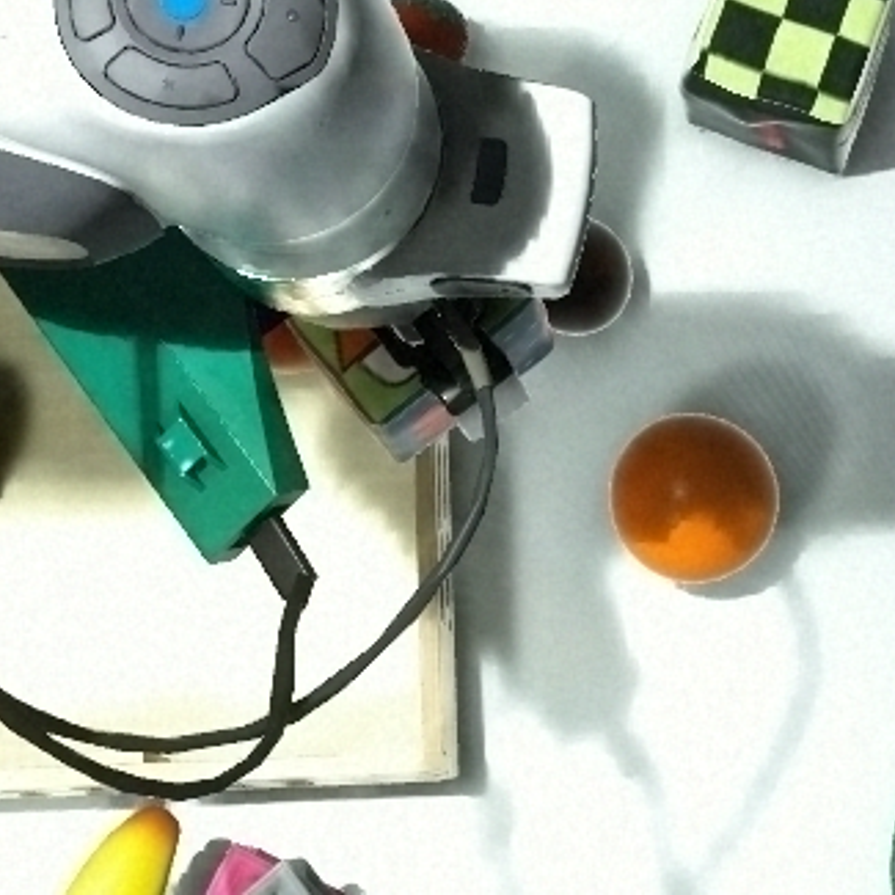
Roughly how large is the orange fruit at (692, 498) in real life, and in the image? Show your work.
True size ≈ 7.1 cm
Edge pixels: (632, 438), (752, 558)
Size in pixels = √((752 - 632)² + (558 - 438)²) = 170 px
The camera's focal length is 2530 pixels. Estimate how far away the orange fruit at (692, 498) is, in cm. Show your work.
Distance from the camera = focal length × true size / size in pixels = 2530 × 7.1 / 170 = 105.7 cm
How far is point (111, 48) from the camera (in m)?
0.64
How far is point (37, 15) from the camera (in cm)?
65.5
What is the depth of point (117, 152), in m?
0.67
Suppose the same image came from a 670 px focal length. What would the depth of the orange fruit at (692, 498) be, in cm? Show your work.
Distance from the camera = focal length × true size / size in pixels = 670 × 7.1 / 170 = 28.0 cm
